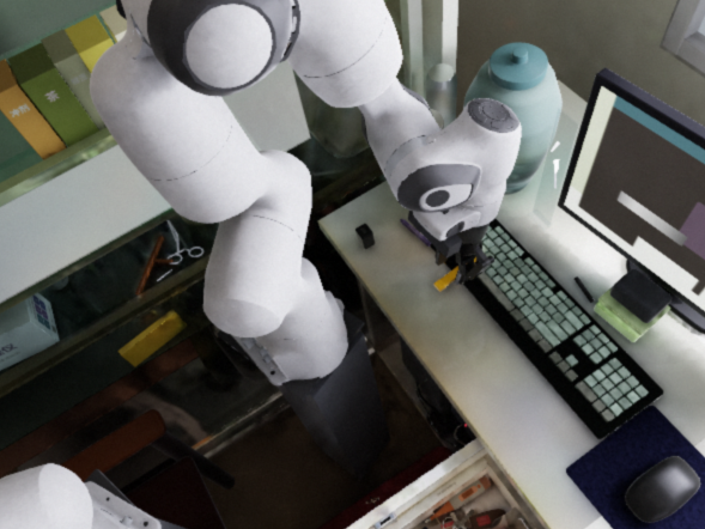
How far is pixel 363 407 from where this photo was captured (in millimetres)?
1293

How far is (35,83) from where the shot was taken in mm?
810

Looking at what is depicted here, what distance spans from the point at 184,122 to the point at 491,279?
671 millimetres

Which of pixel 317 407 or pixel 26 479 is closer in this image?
pixel 26 479

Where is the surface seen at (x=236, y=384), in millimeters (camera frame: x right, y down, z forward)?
(-335, 347, 1741)

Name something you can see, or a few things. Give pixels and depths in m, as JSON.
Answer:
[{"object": "computer mouse", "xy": [678, 488], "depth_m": 0.843}, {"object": "keyboard", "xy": [583, 344], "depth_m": 0.982}, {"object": "orange carton", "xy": [17, 110], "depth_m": 0.827}]

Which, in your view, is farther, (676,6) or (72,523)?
(676,6)

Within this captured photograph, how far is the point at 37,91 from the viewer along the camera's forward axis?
0.82 m

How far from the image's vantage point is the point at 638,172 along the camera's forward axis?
86.0cm

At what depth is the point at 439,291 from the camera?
1.06 m

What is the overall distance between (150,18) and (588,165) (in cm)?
70.9

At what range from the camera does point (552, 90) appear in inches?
37.81

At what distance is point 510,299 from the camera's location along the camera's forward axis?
1039mm

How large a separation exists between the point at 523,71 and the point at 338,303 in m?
0.49

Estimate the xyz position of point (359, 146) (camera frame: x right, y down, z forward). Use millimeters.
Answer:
(16, -259, 1335)

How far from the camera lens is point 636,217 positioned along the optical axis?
92.1cm

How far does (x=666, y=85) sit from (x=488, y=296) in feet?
2.21

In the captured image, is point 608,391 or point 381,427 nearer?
point 608,391
